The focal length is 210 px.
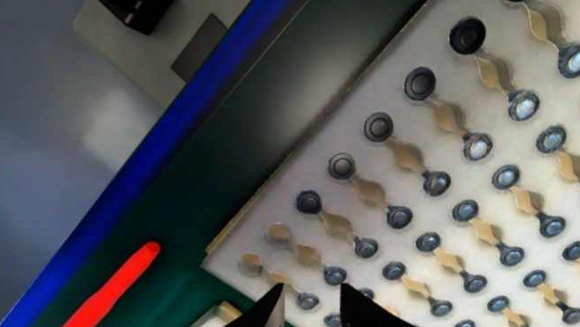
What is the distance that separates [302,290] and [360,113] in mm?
95

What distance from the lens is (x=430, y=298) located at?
0.364ft

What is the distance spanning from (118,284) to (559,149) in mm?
241

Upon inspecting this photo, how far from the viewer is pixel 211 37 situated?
64.5cm

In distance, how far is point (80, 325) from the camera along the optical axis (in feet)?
0.46

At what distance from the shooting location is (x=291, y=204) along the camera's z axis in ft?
0.32

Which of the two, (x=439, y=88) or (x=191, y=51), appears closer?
(x=439, y=88)

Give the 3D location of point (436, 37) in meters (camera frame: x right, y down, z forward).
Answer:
(0.056, -0.047, 0.078)

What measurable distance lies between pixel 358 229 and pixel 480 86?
7.8 centimetres

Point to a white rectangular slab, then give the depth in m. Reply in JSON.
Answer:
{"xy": [503, 63], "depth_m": 0.080}

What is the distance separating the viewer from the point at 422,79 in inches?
3.20

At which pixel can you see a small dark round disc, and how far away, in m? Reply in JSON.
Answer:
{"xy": [307, 201], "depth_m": 0.097}

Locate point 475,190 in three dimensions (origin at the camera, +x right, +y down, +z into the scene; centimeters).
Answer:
(8.6, 1.2, 9.1)

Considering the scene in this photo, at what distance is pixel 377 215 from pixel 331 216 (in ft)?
0.07

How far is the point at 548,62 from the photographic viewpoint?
0.08 meters

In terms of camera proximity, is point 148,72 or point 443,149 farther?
point 148,72

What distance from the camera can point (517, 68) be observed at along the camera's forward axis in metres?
0.08

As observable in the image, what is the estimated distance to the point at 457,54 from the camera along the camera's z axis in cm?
7.9

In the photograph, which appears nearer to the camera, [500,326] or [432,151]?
[432,151]

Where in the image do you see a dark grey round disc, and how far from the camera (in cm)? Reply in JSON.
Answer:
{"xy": [567, 313], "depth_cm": 10.4}
